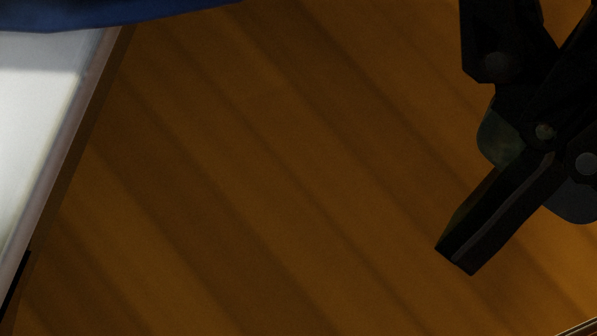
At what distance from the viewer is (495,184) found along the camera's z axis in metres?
0.490

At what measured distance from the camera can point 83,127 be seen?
1248 millimetres

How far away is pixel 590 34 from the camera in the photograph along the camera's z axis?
46.0cm

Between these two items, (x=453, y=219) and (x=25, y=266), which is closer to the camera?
(x=25, y=266)

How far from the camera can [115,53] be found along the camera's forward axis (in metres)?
1.298

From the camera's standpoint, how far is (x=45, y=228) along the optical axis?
3.998 feet

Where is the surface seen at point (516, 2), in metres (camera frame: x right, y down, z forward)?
(0.051, -0.038, 0.490)

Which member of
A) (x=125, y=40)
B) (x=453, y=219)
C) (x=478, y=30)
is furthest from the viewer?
(x=125, y=40)

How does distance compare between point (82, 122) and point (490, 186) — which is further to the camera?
point (82, 122)

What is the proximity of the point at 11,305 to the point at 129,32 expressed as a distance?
99.3 centimetres

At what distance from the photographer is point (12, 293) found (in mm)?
357

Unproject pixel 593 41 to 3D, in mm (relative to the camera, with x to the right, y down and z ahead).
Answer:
(64, -28, 460)

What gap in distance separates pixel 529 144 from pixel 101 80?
2.624ft

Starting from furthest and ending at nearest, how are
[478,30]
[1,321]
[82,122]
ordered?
[82,122], [478,30], [1,321]

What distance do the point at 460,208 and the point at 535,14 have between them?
5.5 centimetres

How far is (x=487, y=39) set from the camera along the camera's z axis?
472mm

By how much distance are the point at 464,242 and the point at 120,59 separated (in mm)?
868

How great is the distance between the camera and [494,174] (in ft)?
1.647

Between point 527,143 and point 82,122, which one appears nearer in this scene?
point 527,143

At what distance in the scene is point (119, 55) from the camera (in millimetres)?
1330

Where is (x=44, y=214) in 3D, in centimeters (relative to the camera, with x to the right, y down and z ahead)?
(-14.3, 2.6, 118.3)

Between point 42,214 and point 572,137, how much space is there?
28.45 inches

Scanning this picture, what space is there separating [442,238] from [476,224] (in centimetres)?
1.1
